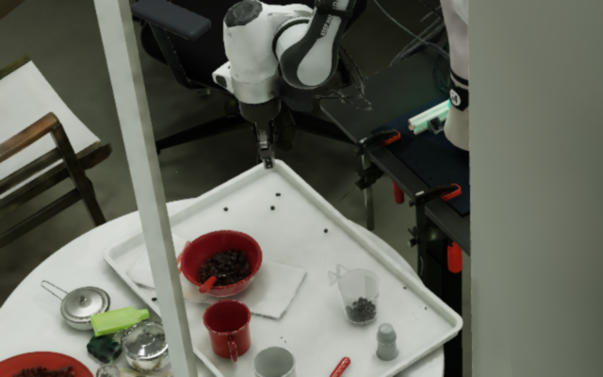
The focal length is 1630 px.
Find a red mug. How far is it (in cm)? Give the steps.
Position in the image: (228, 332)
Opposite edges: (225, 299), (228, 358)
Size in pixels = √((228 − 225)² + (358 − 299)²) = 59 px
Actual size ≈ 11.4 cm
Depth = focal length × actual size / size in pixels = 1630 × 11.4 / 59 = 314.9 cm
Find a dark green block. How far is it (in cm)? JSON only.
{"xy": [101, 347], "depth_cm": 317.8}
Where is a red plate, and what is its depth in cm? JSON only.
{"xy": [46, 358], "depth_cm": 316.4}
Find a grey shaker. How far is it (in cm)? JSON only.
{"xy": [387, 348], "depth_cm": 308.8}
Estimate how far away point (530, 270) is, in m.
1.636
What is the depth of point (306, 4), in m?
4.394
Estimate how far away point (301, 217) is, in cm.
341.7
